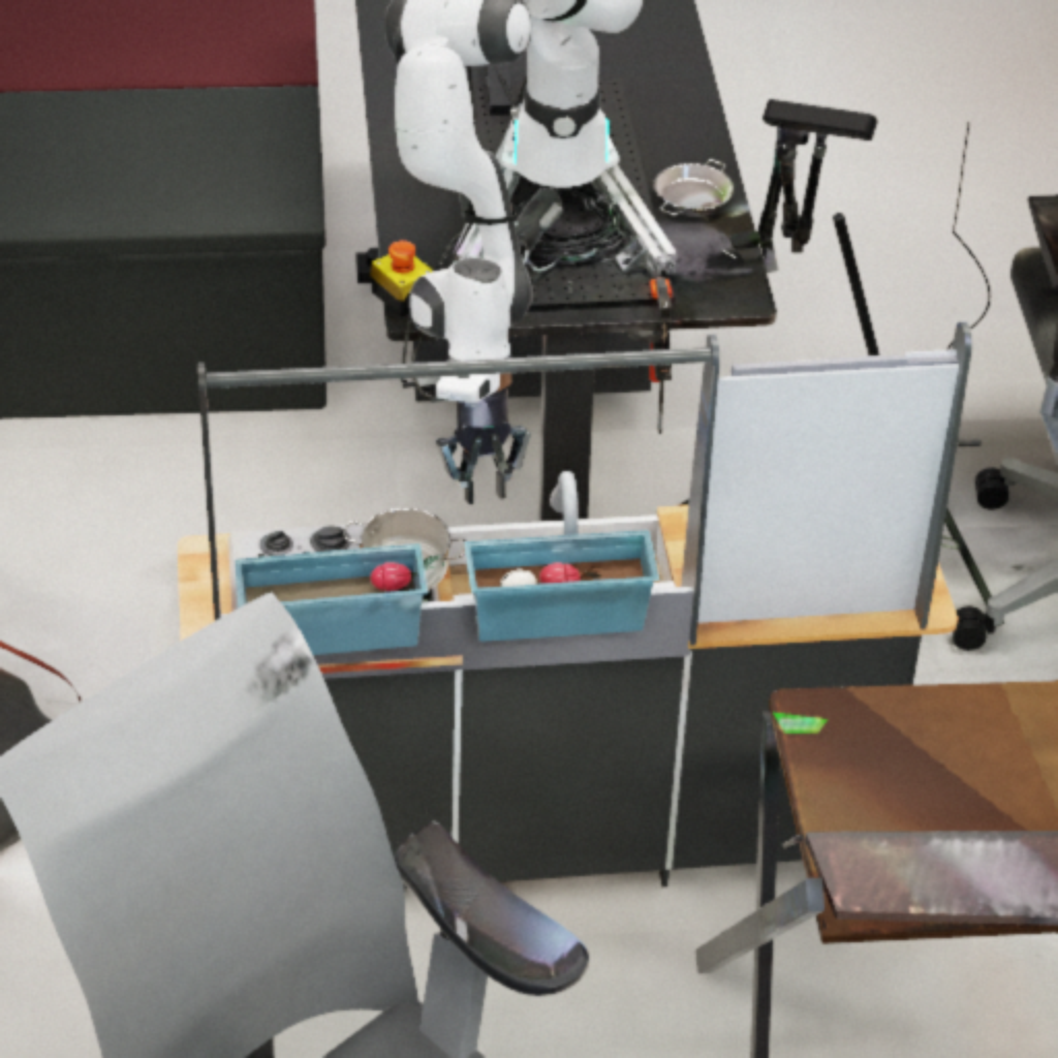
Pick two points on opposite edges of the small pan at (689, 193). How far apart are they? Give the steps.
Physical size ≈ 12.4 cm
Edge pixels: (657, 195), (733, 184)
Size in pixels = √((733 − 657)² + (195 − 184)²) = 77 px
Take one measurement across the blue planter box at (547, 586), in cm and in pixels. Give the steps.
Physical size ≈ 26.0 cm
Edge pixels: (471, 591), (659, 579)
Size in pixels = √((659 − 471)² + (591 − 579)²) = 188 px
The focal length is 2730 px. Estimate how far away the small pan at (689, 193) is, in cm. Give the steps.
Depth = focal length × physical size ÷ size in pixels = 2730 × 12.4 ÷ 77 = 439.6 cm
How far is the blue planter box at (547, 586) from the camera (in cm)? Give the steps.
Depth = focal length × physical size ÷ size in pixels = 2730 × 26.0 ÷ 188 = 377.6 cm
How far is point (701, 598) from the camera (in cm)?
391.7
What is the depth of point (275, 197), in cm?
494.3
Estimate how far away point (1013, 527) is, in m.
4.98
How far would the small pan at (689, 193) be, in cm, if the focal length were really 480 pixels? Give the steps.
Depth = focal length × physical size ÷ size in pixels = 480 × 12.4 ÷ 77 = 77.3 cm
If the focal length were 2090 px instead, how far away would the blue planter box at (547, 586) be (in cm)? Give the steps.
Depth = focal length × physical size ÷ size in pixels = 2090 × 26.0 ÷ 188 = 289.0 cm
